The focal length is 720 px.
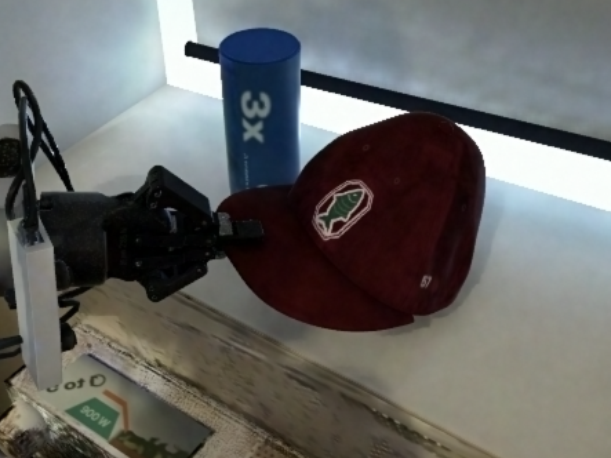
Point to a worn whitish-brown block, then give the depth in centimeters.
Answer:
(18, 432), 81.6 centimeters

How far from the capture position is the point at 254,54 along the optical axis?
2.175 feet

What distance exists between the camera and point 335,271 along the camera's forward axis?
1.979ft

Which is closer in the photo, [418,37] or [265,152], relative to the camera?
[265,152]

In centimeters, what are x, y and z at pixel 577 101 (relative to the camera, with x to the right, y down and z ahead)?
(30.3, -14.3, 82.3)

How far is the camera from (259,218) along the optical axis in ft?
2.044

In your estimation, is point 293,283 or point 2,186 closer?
point 2,186

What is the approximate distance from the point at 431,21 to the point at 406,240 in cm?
35.6

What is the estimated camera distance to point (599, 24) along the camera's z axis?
75.7cm

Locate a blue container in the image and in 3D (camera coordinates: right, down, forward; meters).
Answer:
[271,162], at (-0.034, -0.066, 0.716)

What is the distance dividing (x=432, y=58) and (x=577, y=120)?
0.595 ft

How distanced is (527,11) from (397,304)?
0.379m

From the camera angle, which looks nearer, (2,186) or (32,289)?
(32,289)

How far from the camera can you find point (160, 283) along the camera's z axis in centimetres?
60.1

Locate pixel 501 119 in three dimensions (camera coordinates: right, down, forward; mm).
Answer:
(230, -129, 862)

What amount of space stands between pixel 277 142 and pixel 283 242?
0.137 m

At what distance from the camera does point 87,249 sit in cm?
53.1

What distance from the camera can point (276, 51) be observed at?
66.7cm

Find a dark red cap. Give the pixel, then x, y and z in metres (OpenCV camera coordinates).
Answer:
(345,233), at (0.033, 0.004, 0.609)

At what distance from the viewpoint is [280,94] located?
26.50 inches
